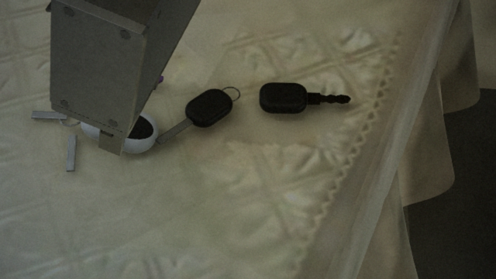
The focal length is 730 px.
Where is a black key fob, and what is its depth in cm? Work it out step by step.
Pixel: (219, 104)
Edges: (188, 102), (205, 127)
Apparent size = sqrt((205 - 188)**2 + (127 - 102)**2) = 30 px
Physical size ~ 2.3 cm
Depth = focal length * physical size / apparent size = 730 * 2.3 / 30 = 56.0 cm
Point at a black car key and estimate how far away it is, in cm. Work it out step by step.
Pixel: (290, 97)
Edges: (258, 98), (351, 98)
Apparent size = 351 - 258 = 93 px
Physical size ~ 6.8 cm
Depth = focal length * physical size / apparent size = 730 * 6.8 / 93 = 53.4 cm
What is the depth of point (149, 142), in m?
0.504
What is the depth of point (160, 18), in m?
0.336
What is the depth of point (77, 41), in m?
0.332
